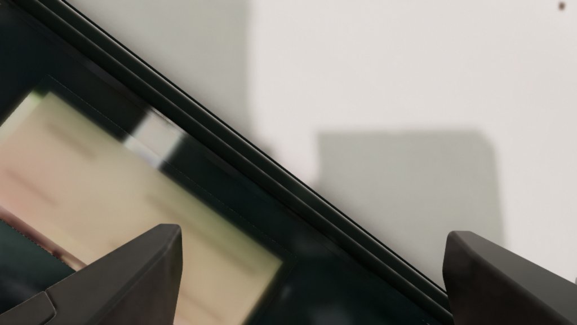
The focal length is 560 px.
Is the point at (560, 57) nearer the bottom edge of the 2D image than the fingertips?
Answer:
No.
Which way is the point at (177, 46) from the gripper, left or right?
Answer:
Hmm, left.
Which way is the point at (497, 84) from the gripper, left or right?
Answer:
Hmm, right.
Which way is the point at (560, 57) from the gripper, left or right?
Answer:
Hmm, right.
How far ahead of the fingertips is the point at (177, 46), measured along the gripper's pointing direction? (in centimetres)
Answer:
Close to 5.8 cm.
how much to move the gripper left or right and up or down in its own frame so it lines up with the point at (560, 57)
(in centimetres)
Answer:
Move 8.8 cm to the right and 2.2 cm up.
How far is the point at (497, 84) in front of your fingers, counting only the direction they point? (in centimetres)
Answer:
About 7.9 cm.
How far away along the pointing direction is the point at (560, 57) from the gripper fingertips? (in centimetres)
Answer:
Close to 9.0 cm.
